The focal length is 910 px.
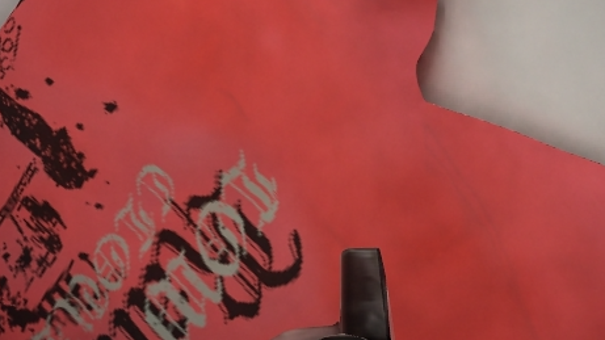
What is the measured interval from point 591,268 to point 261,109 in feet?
0.48

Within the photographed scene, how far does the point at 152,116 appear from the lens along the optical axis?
0.38 metres

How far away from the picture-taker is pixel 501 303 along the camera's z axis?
383mm

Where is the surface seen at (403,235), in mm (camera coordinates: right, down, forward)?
(42, 27, 375)

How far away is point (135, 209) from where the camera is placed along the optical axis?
398 mm

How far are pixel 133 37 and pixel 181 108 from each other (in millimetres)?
36

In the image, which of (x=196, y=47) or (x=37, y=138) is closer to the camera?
(x=196, y=47)

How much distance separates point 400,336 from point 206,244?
9.3 cm

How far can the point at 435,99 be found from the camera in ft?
1.24

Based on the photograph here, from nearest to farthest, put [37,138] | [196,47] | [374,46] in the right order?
[374,46]
[196,47]
[37,138]

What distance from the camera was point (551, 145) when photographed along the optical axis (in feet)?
1.22

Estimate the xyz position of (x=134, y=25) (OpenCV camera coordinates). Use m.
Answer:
(-0.070, -0.060, 0.380)

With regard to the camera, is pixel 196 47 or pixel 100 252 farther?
pixel 100 252

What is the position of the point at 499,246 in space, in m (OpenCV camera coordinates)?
(0.081, 0.031, 0.375)

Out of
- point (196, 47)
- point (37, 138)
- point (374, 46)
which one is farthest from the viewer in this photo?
point (37, 138)

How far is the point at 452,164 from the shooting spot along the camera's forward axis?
14.41 inches

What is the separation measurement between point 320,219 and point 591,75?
0.12m

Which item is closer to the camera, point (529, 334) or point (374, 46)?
point (374, 46)

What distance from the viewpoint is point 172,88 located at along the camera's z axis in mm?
377

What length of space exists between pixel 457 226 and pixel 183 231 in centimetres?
11.8

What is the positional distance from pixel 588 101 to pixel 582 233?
0.172 ft

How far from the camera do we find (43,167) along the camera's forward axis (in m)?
0.40

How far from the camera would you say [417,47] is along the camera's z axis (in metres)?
0.35
